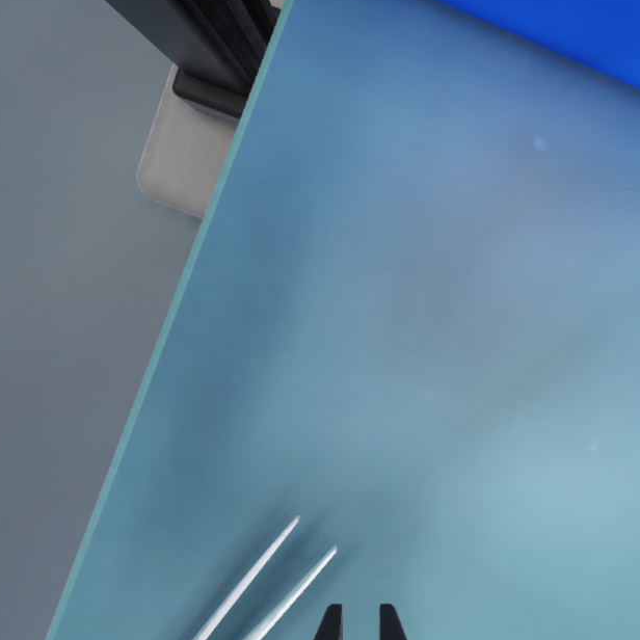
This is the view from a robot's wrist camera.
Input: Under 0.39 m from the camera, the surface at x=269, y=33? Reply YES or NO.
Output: NO.
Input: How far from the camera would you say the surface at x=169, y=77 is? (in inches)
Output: That's 25.8 in.
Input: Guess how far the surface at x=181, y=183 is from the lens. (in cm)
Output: 67.6 cm, roughly.
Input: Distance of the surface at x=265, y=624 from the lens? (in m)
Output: Roughly 0.146 m.
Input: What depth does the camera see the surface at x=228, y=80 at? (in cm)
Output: Somewhere near 50.2 cm.
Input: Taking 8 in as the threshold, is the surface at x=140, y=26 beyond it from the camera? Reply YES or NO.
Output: YES.
